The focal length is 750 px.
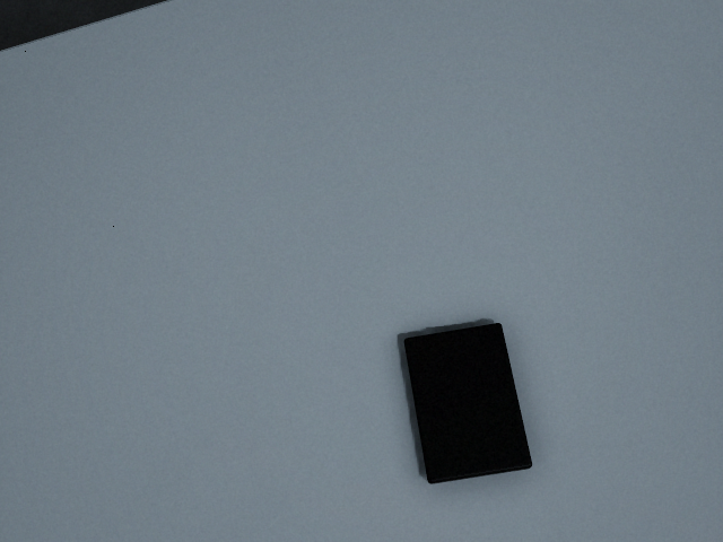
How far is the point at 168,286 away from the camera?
0.671 feet

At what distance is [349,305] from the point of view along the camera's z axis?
0.197 meters

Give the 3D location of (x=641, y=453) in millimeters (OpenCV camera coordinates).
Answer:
(66, 43, 178)

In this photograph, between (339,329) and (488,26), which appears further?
(488,26)

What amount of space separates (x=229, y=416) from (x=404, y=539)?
0.053 m

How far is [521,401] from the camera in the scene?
185 mm

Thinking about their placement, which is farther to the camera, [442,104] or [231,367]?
[442,104]

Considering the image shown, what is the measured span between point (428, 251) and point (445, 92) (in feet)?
0.164

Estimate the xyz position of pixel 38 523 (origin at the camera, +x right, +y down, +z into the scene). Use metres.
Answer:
(-0.080, 0.063, 0.186)

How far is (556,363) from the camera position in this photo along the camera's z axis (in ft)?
0.614

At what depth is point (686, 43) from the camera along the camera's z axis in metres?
0.215

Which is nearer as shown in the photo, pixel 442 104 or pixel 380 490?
pixel 380 490

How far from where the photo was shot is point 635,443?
179 millimetres

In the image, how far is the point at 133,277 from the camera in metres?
0.206

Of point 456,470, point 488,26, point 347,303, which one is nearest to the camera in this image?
point 456,470

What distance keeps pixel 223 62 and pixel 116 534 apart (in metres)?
0.137

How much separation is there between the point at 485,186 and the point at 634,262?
0.144 ft

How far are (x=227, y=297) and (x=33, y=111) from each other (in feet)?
0.294

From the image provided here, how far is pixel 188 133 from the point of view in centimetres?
22.1

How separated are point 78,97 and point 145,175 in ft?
0.120

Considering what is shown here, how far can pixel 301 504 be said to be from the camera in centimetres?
18.1

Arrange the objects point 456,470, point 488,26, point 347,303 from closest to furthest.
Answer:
point 456,470
point 347,303
point 488,26

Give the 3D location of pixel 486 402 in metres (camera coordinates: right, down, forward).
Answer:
(0.030, 0.032, 0.181)
